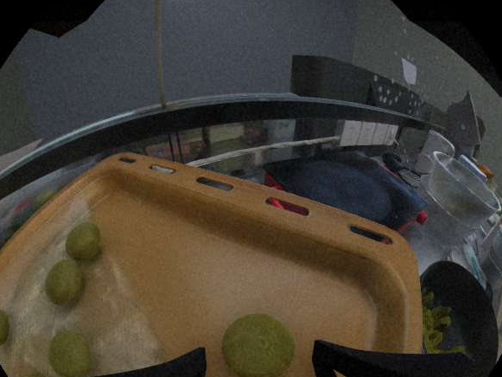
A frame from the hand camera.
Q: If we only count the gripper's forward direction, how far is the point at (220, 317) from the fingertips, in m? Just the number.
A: 0.023
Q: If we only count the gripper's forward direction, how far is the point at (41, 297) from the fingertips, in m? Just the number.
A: 0.007
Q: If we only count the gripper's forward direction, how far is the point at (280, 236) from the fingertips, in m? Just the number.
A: 0.052
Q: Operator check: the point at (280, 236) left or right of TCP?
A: right
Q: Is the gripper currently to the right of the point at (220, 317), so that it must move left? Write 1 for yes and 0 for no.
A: 1
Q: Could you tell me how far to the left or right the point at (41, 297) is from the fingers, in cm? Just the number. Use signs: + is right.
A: -18.3
